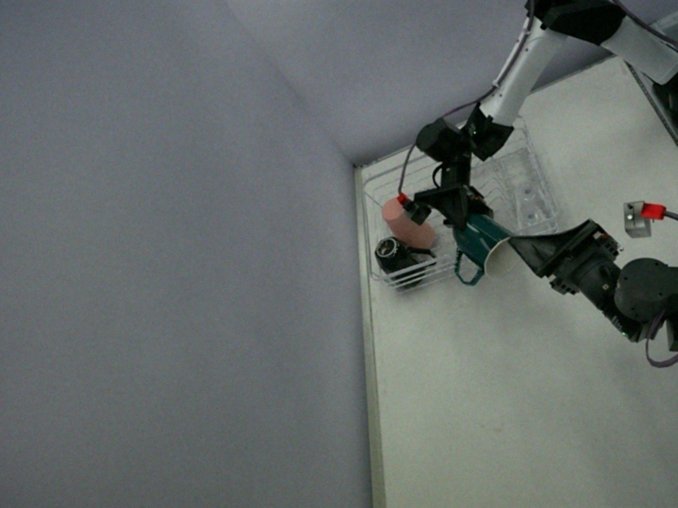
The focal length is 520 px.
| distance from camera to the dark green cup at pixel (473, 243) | 0.890 m. |
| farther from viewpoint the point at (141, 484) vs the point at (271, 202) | The point at (271, 202). |
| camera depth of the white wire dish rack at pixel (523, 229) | 1.000 m. |
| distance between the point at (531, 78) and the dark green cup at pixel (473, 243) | 0.308 m. |
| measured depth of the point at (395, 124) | 1.467 m. |
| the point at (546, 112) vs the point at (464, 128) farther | The point at (546, 112). |
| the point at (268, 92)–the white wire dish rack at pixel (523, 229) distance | 0.651 m. |
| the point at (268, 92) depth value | 1.223 m. |
